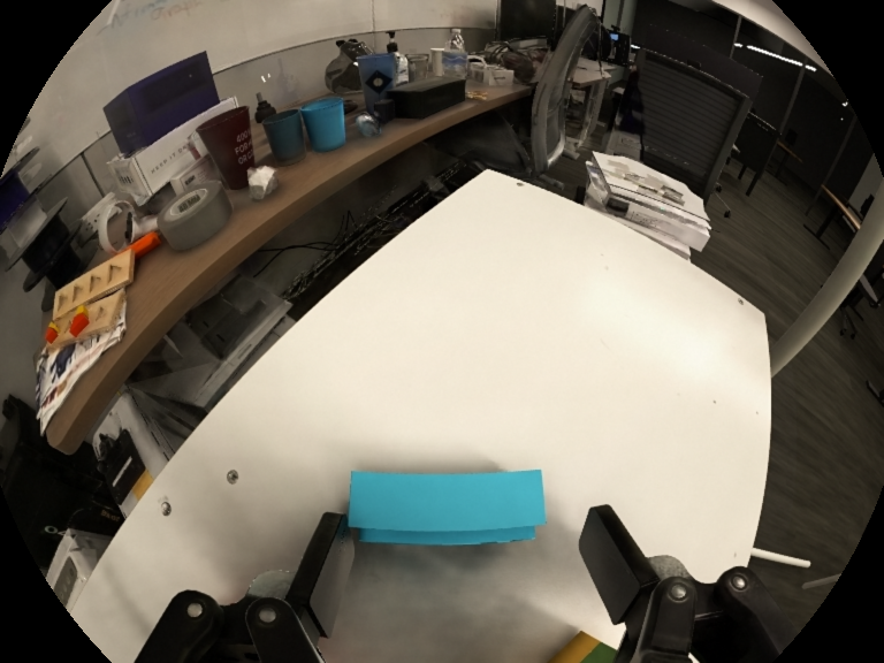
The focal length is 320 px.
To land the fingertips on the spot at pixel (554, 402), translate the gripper 0.04 metres to the right, 0.02 metres up and 0.05 metres forward.
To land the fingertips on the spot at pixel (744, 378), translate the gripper 0.20 metres to the right, 0.02 metres up and 0.05 metres forward.
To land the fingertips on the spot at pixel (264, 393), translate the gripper 0.10 metres to the left, 0.02 metres up and 0.05 metres forward.
